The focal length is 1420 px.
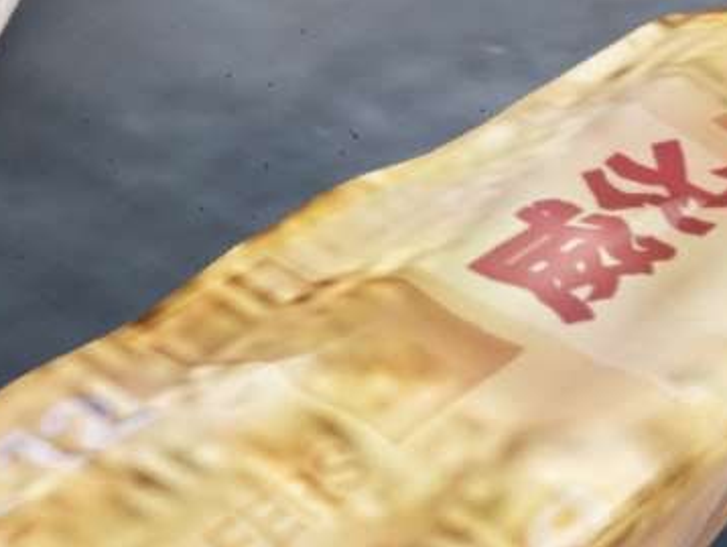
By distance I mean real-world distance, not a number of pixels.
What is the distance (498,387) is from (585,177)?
47 mm

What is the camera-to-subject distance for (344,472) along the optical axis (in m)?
0.154

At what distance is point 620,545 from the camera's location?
0.517 ft

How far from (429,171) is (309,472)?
65 millimetres

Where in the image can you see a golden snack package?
(342, 523)

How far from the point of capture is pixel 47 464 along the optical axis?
15.0 cm

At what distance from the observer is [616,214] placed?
0.193 meters

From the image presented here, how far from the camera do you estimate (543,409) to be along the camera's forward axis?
16.3cm

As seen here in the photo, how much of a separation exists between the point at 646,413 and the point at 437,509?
0.028 m

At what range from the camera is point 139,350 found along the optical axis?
16.7cm

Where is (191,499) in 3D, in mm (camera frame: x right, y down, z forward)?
(-18, 24, 147)

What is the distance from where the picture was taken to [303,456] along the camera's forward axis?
0.506ft

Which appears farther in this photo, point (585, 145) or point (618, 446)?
point (585, 145)

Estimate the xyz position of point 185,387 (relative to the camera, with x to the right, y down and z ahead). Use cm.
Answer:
(-2.0, 1.3, 16.1)

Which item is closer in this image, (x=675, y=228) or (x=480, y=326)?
(x=480, y=326)

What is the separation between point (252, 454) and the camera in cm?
15.4

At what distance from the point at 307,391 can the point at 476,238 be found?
0.035 meters
